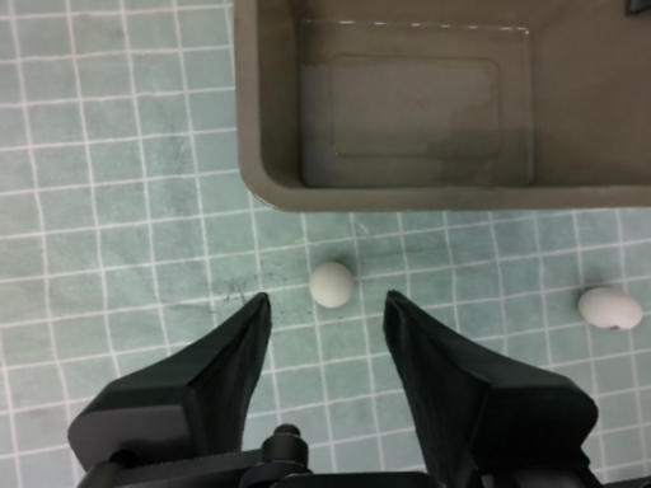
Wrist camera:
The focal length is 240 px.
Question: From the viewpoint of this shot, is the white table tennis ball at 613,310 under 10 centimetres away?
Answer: No

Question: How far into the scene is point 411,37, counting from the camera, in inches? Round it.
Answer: 9

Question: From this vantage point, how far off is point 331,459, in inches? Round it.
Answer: 9

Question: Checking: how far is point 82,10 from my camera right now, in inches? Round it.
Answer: 9

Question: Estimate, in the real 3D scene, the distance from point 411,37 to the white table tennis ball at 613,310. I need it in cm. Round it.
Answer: 32

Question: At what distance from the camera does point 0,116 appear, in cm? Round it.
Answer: 22

